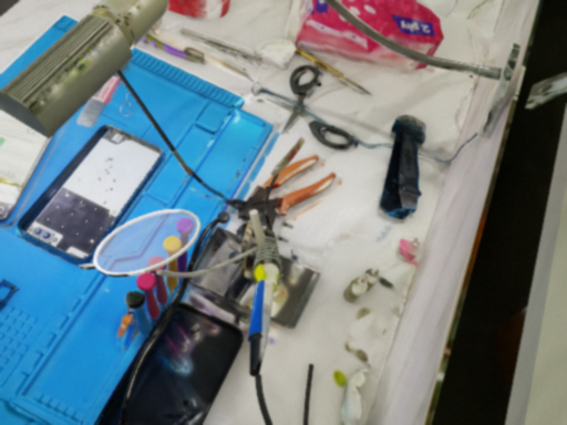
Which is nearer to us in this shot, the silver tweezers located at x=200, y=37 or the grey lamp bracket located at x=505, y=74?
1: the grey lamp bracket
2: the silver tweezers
1
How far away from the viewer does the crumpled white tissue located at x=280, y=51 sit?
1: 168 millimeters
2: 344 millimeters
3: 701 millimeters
3
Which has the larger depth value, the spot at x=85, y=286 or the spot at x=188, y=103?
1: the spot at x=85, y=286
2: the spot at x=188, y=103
2
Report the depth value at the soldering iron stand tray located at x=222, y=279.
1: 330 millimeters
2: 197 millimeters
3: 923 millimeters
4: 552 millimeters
4
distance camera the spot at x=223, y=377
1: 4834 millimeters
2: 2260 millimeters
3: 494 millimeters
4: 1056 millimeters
3
